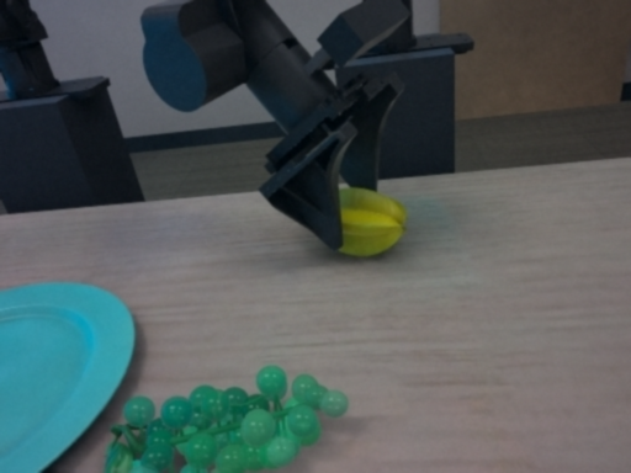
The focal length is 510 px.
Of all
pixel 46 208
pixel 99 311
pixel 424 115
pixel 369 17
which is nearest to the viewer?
pixel 369 17

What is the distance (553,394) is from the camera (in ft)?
0.99

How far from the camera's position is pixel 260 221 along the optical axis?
545mm

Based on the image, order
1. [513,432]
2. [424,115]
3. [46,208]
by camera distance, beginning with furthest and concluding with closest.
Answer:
[46,208], [424,115], [513,432]

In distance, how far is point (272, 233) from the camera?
0.52 m

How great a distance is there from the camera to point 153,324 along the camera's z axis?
0.41 meters

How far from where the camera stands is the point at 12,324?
0.43 m

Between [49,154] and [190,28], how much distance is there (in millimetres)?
453

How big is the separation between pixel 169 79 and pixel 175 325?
0.19 m

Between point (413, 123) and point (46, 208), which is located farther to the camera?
point (46, 208)

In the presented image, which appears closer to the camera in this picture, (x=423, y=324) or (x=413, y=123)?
(x=423, y=324)

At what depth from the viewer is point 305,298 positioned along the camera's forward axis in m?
0.42

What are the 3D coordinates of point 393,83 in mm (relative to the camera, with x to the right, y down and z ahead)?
(66, -129, 432)

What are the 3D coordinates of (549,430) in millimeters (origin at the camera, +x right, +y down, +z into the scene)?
(129, 107, 283)

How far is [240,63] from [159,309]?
21.1 cm

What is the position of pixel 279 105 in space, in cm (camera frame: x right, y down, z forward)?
(-2.9, -10.4, 40.8)

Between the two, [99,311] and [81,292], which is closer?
[99,311]

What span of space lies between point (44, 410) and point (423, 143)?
19.71 inches

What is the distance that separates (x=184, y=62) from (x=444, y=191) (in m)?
0.31

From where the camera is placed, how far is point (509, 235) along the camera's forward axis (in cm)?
45.6

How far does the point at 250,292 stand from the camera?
435 millimetres

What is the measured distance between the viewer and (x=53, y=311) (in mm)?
433

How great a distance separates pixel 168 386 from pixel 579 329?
28.2cm
